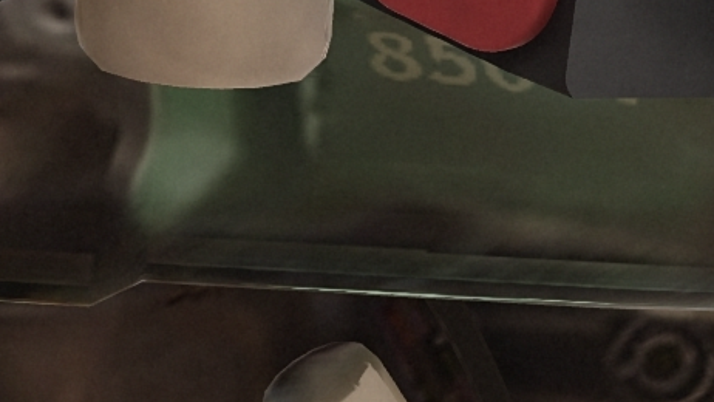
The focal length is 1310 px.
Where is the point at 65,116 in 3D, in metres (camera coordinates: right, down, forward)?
(-0.045, -0.013, 0.198)

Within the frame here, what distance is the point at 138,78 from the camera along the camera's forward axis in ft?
0.503

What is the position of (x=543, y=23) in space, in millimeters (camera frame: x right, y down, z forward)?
(17, -16, 122)

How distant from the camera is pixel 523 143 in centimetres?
22.0

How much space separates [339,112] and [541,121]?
3.4 centimetres

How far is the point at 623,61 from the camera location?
122 millimetres

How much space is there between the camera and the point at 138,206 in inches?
8.21

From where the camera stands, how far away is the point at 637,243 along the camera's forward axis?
23.1 cm

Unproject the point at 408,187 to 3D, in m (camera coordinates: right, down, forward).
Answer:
(0.008, -0.002, 0.218)

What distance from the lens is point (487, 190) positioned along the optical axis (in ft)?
0.724

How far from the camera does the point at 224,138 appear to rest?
209 millimetres

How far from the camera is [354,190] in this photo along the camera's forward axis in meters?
0.216

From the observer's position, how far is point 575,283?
23.7cm
